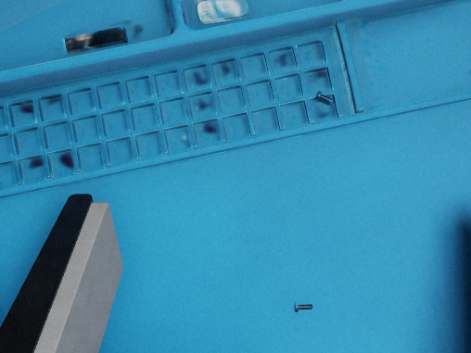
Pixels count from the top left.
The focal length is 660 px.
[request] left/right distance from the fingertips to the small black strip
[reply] Left: 4.5 cm
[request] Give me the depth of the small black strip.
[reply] 16.1 cm
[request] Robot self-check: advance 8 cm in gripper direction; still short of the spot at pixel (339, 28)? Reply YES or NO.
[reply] NO
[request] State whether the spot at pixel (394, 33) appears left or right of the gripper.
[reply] Right
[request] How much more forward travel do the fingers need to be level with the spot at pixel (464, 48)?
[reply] 5.4 cm
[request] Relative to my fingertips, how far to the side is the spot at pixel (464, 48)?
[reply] Right: 3.9 cm
